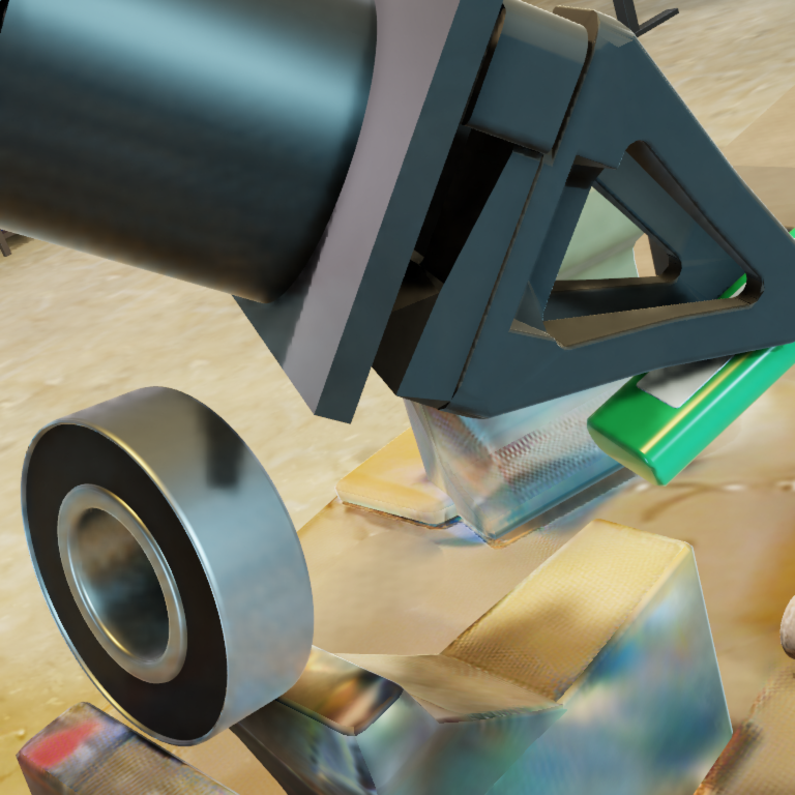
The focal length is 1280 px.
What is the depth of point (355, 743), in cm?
23.7
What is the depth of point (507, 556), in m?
0.460
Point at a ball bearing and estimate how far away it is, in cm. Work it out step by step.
Position in the image: (189, 630)
Endpoints: (91, 405), (246, 716)
Span in pixels = sqrt((246 - 91)^2 + (716 - 405)^2) = 347 px
Physical span: about 6.1 cm
Distance = focal length * physical span / span in pixels = 1280 * 6.1 / 347 = 22.5 cm
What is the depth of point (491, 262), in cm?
20.2
